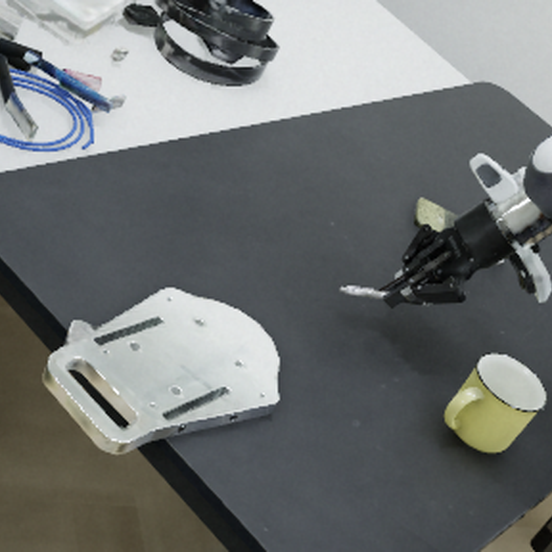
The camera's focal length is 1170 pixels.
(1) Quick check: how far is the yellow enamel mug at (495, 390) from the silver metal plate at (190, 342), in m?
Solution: 0.40 m
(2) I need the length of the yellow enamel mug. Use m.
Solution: 0.12 m
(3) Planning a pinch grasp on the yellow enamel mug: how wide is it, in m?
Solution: 0.09 m
